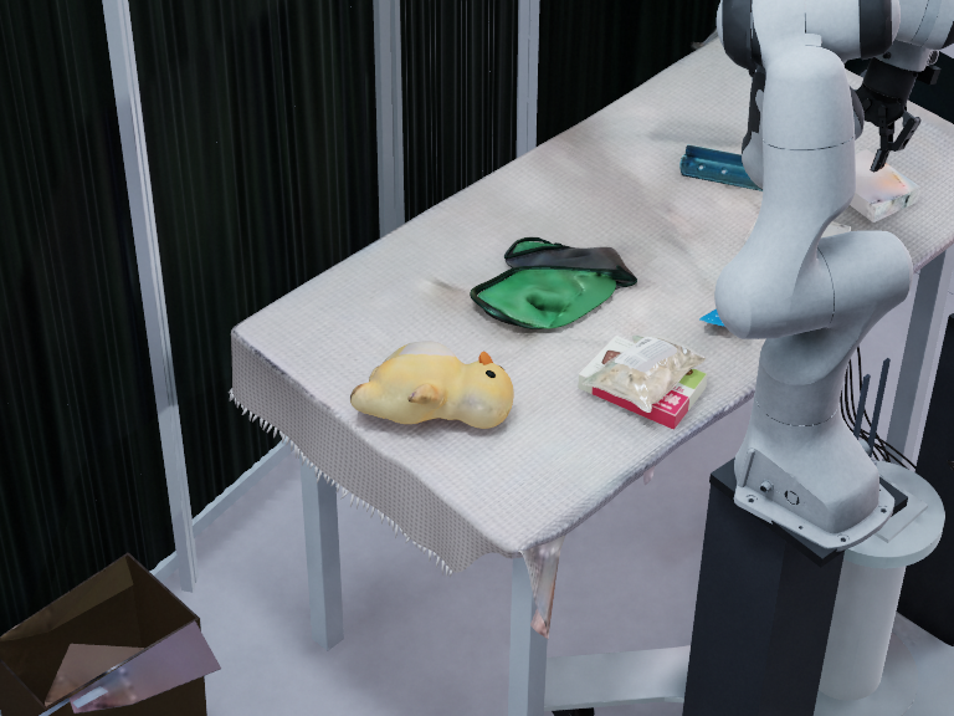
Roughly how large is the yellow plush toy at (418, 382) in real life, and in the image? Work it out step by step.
Real size ≈ 19.8 cm
Endpoints: (368, 379), (512, 388)
Size in pixels = √((512 − 368)² + (388 − 379)²) = 144 px
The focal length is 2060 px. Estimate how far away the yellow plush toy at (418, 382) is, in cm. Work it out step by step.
Depth = focal length × real size ÷ size in pixels = 2060 × 19.8 ÷ 144 = 283.2 cm
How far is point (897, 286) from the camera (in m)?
2.546
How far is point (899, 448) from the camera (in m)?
3.730
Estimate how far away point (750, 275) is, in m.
2.501
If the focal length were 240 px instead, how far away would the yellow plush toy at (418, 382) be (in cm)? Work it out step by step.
Depth = focal length × real size ÷ size in pixels = 240 × 19.8 ÷ 144 = 33.0 cm
